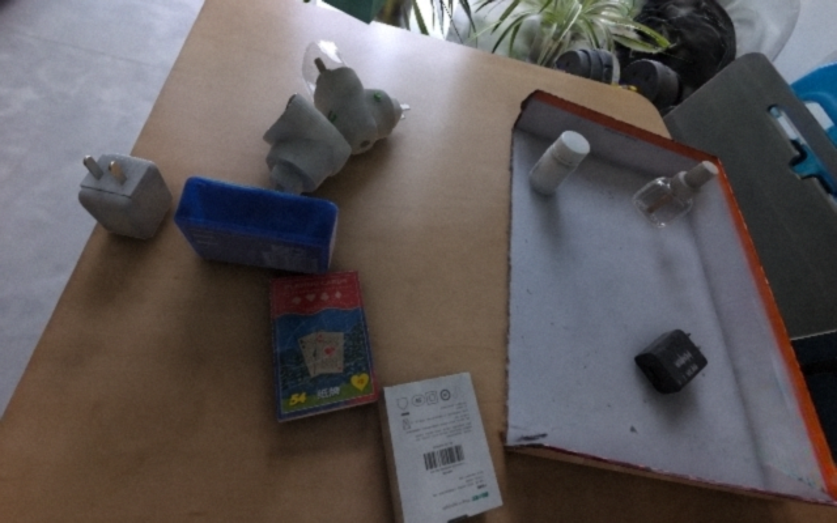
What's the white plug-in vaporizer at (306,148)'s width, in meters? Tell me briefly. 0.063m
Depth reading at the white carton box at (441,447), in meters? Answer in a sentence. I'd estimate 0.207m.
which one closer to camera, the white plug-in vaporizer at (306,148) or the blue plastic box at (287,228)? Tell me briefly. The blue plastic box, by the look of it.
Guess how far the clear refill bottle at (662,198) is from the lens. Use meters. Tell me briefly. Roughly 0.359m.
